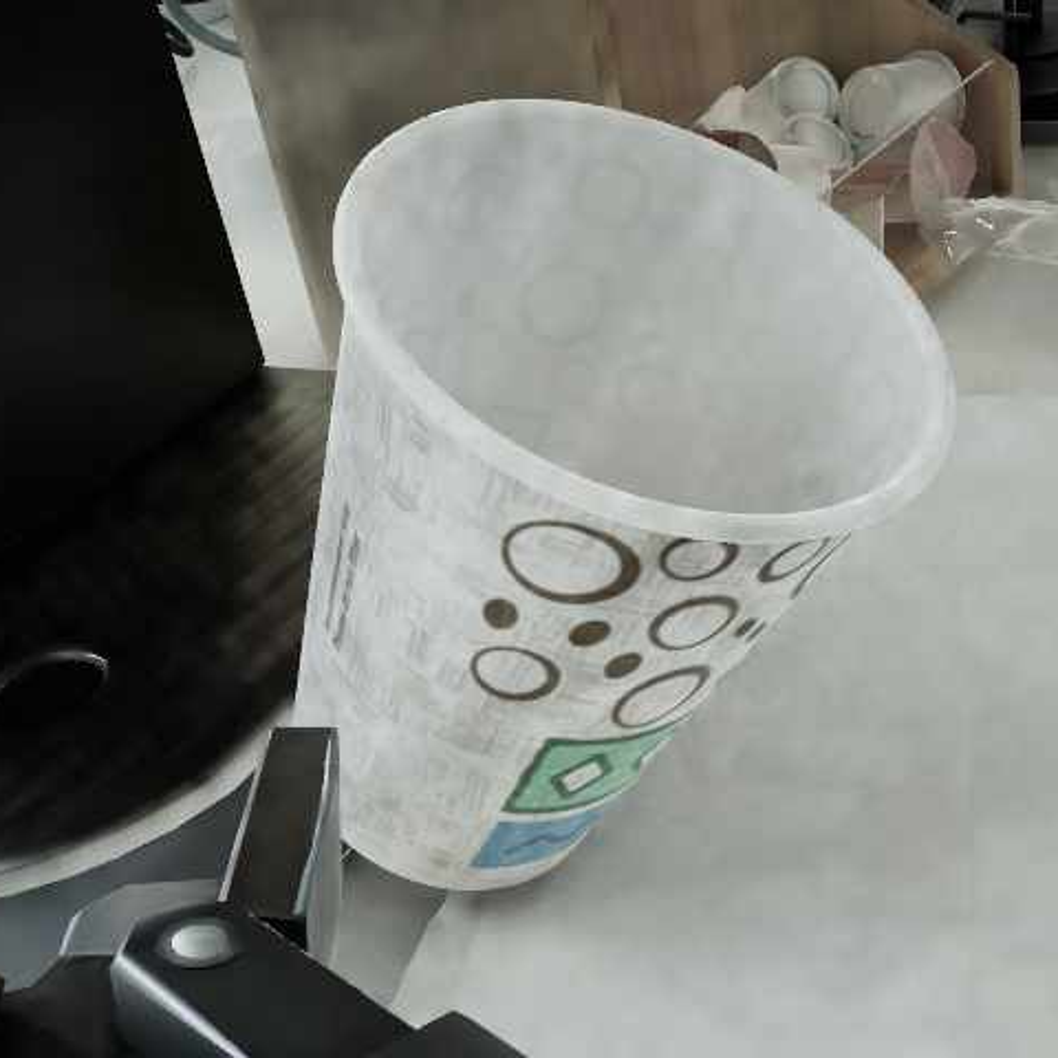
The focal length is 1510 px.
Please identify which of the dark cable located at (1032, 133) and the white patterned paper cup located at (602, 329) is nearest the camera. The nearer one is the white patterned paper cup.
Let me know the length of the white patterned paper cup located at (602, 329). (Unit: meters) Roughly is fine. Around 0.11 m long.
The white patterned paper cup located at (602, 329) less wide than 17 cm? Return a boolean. true
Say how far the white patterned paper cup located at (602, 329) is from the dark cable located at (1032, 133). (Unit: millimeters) Straight line: 339 mm.
